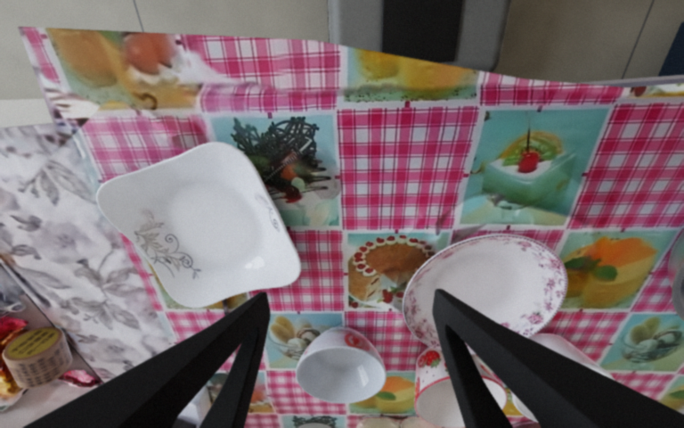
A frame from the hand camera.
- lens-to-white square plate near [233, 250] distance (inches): 12
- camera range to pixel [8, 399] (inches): 15
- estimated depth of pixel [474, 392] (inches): 3
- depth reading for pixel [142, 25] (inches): 32
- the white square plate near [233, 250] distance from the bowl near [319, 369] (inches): 8
